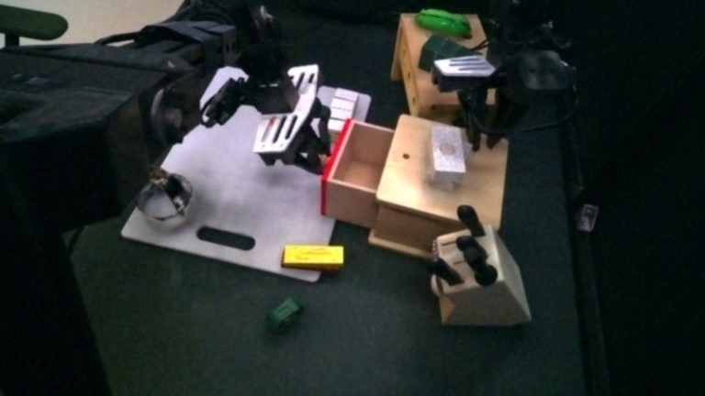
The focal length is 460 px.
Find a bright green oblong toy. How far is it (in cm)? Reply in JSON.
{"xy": [424, 23], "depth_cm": 69.7}
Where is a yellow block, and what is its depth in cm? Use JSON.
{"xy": [334, 254], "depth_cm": 59.1}
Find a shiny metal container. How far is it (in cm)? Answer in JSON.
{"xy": [160, 182], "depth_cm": 57.6}
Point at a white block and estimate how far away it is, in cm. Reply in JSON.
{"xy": [442, 154], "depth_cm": 53.7}
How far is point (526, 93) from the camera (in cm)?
43.7
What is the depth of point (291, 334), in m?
0.558
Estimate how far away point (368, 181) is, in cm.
67.9
